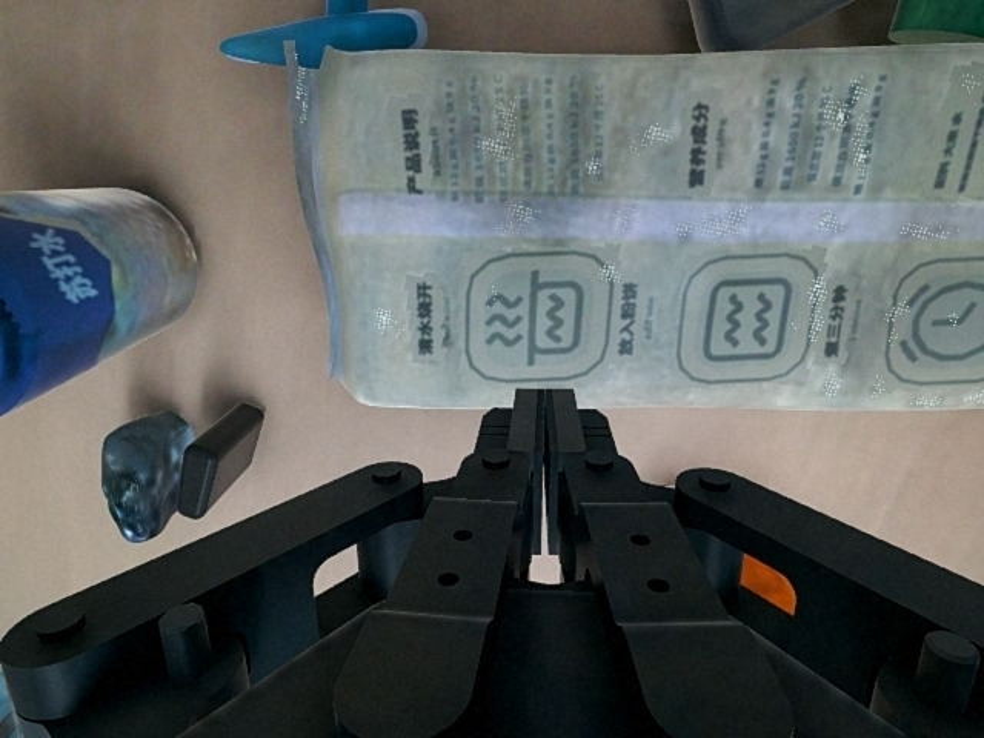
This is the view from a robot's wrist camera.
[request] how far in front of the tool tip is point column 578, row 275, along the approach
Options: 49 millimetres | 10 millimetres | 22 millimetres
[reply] 49 millimetres
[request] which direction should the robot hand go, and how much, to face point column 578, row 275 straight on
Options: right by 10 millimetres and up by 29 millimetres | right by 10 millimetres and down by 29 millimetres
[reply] right by 10 millimetres and up by 29 millimetres
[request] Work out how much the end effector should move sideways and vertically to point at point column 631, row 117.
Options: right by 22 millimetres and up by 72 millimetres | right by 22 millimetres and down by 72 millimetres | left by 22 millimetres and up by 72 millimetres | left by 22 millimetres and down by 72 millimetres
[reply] right by 22 millimetres and up by 72 millimetres
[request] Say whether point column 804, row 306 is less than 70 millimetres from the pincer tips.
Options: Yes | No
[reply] No
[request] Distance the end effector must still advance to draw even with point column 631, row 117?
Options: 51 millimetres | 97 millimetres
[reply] 51 millimetres
